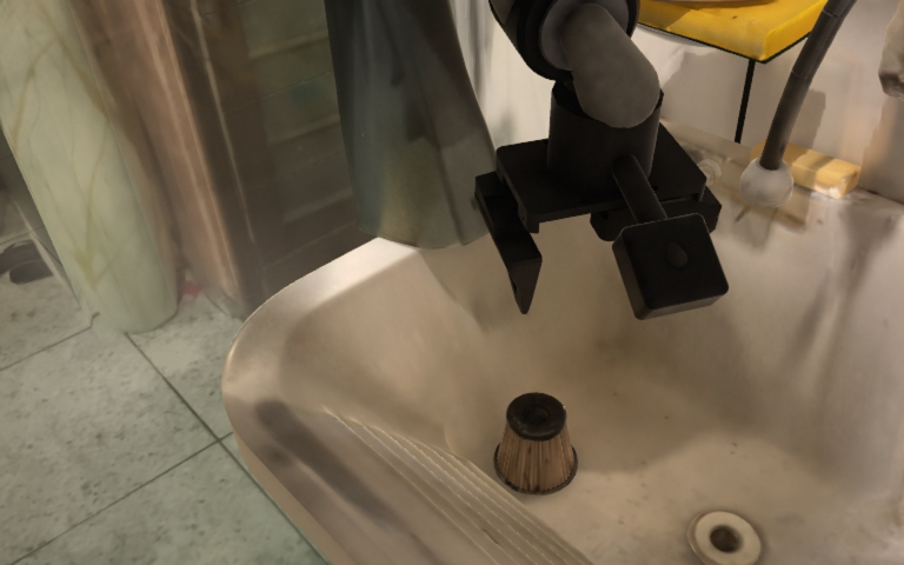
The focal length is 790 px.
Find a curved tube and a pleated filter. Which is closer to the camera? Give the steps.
Curved tube: pixel (757, 190), depth ≈ 42.1 cm
Pleated filter: pixel (536, 451), depth ≈ 62.5 cm
Depths: 42.1 < 62.5
Closer: curved tube
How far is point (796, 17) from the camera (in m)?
0.441
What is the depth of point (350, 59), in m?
0.526
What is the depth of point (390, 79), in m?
0.516
